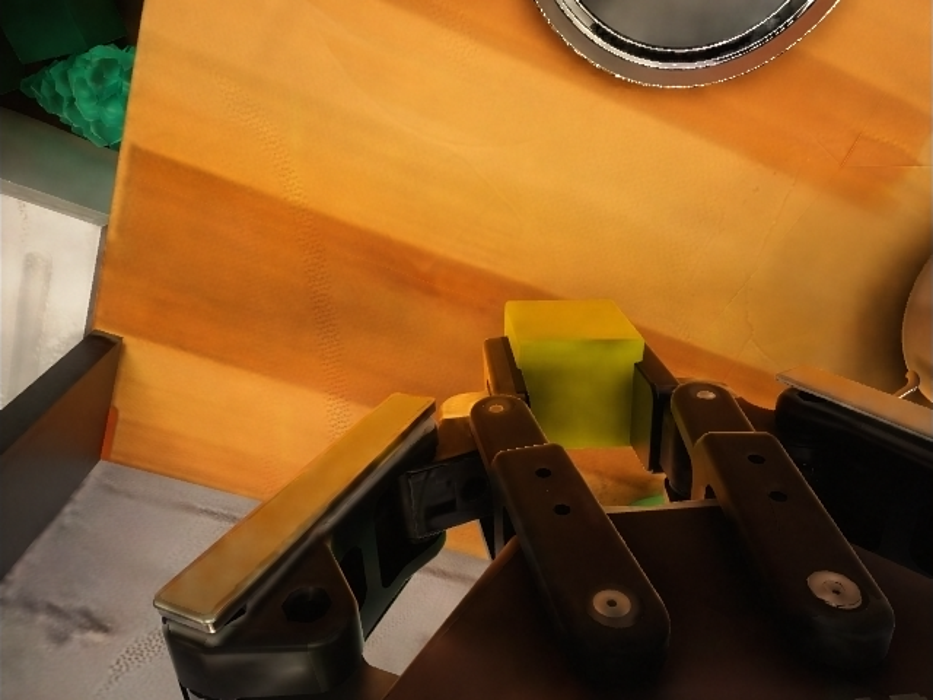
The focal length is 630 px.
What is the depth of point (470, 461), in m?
0.119
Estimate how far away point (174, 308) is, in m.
0.202
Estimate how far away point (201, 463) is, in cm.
22.7
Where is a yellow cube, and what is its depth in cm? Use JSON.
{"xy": [567, 363], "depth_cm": 14.5}
